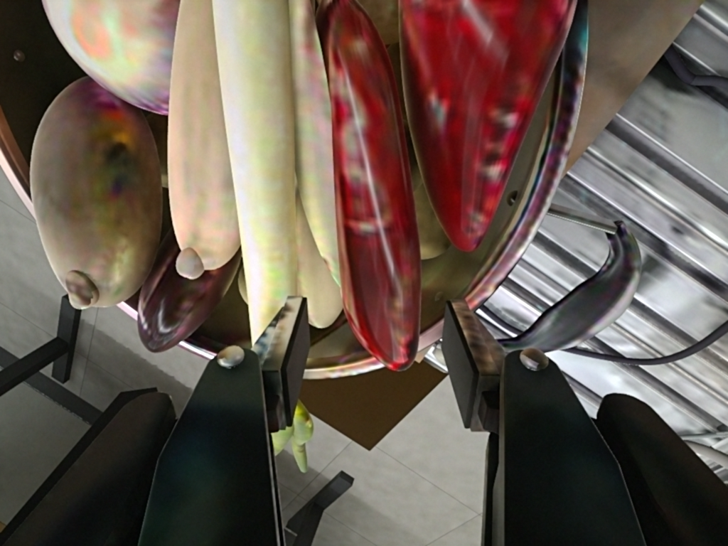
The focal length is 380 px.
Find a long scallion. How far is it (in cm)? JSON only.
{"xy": [277, 121], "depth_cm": 11.3}
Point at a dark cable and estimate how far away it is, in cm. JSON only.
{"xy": [690, 350], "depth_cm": 25.5}
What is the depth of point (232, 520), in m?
0.054
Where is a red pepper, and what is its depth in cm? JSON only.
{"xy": [357, 106], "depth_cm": 10.9}
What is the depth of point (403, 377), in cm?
61.4
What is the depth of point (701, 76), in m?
0.205
